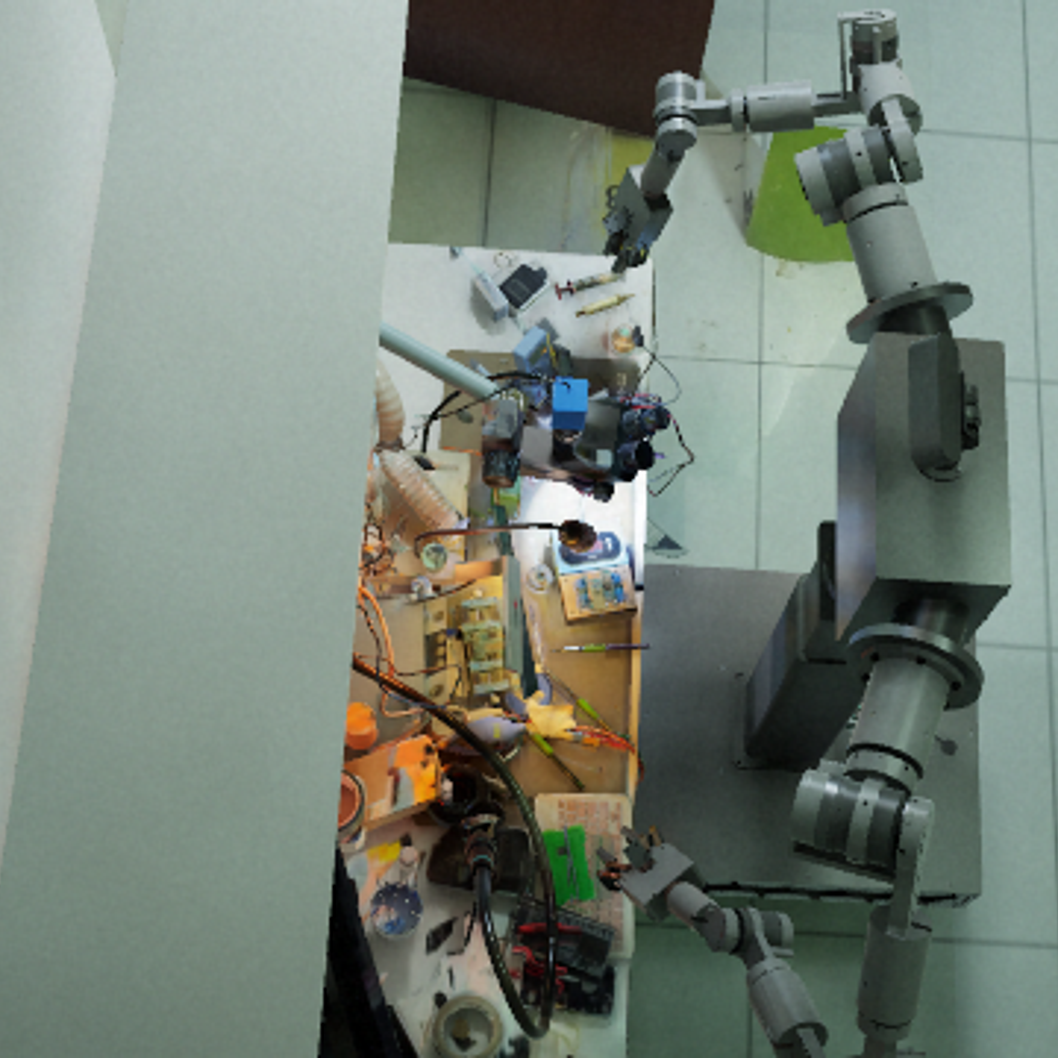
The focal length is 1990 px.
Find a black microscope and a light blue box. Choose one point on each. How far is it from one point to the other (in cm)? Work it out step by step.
Black microscope: pixel (574, 454), depth ≈ 289.3 cm
Light blue box: pixel (577, 592), depth ≈ 312.6 cm
Difference in the image plane ≈ 20.8 cm
Depth difference = 312.6 − 289.3 = 23.3 cm
Distance = √(difference in the image plane² + depth difference²) = √(20.8² + 23.3²) = 31.2 cm
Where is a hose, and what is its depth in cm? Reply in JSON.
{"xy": [501, 968], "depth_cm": 264.4}
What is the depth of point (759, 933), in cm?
260.2
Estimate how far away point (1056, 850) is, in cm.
389.3
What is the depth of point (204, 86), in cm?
255.7
